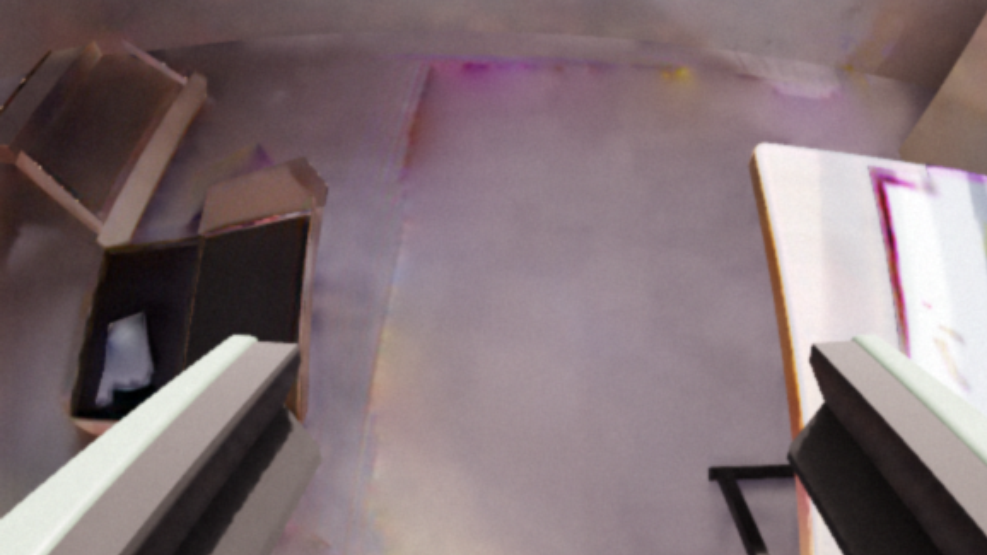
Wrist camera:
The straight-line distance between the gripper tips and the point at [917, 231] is 41.2 cm.
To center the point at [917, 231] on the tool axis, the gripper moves 29.4 cm right and 4.4 cm down.
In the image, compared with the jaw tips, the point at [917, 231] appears higher.
